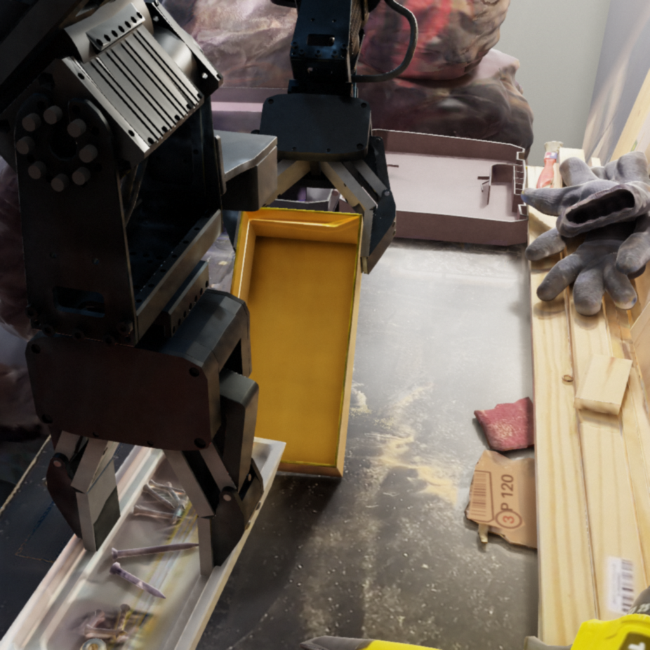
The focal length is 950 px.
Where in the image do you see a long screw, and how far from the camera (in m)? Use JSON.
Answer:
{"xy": [163, 548], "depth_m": 0.462}

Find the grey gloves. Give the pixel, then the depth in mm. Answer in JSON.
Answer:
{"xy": [595, 207], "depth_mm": 865}

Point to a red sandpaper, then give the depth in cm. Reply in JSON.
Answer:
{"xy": [497, 421], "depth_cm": 70.2}

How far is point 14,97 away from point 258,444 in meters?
0.256

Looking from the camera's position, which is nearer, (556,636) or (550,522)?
(556,636)

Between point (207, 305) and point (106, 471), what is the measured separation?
4.34 inches

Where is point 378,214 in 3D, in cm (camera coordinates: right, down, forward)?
(3.7, -7.8, 66.9)

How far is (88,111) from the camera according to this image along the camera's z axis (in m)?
0.298

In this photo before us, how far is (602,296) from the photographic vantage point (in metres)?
0.819

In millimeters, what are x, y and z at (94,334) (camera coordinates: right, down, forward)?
(-83, 4, 342)

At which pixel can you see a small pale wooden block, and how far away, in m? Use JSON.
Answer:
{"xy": [610, 382], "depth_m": 0.685}

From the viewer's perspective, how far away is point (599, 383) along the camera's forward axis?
68.5 centimetres

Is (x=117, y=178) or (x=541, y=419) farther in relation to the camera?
(x=541, y=419)

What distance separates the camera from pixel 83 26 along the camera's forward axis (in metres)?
0.310

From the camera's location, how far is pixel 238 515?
419mm

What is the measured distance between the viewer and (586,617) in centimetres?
51.8

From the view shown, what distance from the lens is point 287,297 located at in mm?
690

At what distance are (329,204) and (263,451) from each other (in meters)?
0.527

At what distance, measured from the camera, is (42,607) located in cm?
42.1

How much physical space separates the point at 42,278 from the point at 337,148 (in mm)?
372

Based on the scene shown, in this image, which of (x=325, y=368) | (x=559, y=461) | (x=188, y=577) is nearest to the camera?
(x=188, y=577)
